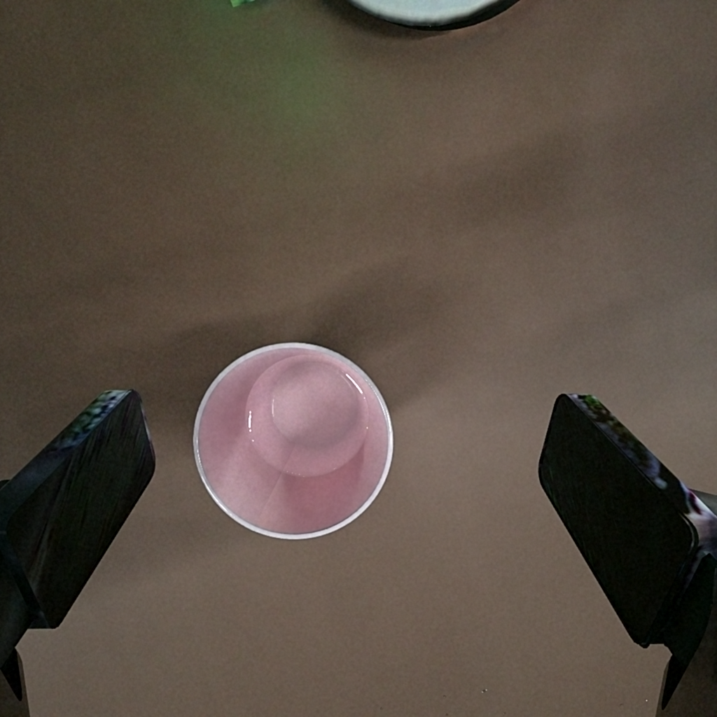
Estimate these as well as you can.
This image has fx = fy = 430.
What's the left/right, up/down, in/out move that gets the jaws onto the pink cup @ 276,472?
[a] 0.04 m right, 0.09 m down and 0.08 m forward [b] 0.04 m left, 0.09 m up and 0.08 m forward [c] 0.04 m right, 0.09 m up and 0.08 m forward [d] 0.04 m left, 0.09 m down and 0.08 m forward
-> d
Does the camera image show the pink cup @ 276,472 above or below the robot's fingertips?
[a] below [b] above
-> a
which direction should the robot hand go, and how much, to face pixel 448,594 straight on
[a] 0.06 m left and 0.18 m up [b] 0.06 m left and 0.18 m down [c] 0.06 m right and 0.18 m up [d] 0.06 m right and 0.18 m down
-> d
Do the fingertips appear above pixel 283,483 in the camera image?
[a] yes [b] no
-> a
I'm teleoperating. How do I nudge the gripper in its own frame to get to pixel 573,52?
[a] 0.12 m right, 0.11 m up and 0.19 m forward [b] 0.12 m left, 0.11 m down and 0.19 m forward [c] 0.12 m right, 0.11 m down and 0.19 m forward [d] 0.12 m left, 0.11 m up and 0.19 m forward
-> a
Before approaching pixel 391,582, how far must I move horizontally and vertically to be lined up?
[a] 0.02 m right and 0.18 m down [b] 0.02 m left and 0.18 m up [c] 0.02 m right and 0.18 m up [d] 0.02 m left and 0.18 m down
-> a
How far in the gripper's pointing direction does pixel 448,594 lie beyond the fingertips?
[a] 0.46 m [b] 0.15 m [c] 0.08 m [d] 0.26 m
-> c
